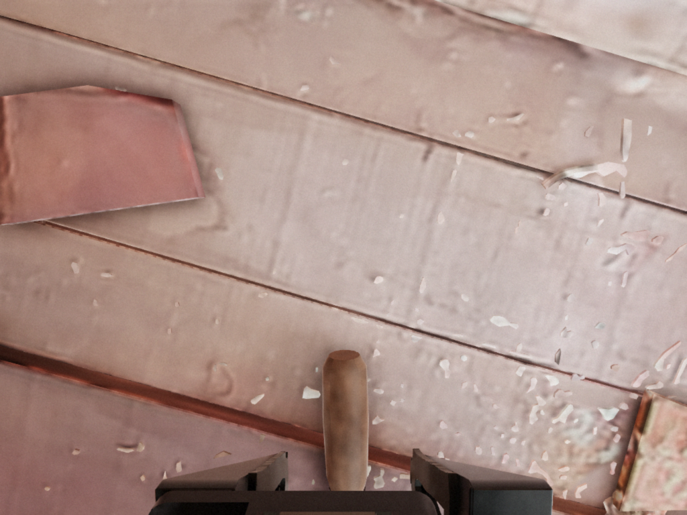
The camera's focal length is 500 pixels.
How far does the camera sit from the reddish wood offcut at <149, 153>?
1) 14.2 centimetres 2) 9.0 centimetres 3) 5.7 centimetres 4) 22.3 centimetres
4
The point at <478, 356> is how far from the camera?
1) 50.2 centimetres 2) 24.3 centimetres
2
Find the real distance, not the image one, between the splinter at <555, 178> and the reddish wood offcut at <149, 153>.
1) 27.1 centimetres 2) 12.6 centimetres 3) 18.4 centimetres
3
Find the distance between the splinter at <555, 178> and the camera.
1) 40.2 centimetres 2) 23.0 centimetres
2
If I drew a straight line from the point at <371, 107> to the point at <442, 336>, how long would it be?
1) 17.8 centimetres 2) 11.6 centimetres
2
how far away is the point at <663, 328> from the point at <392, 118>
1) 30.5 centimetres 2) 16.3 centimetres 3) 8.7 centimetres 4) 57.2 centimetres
2
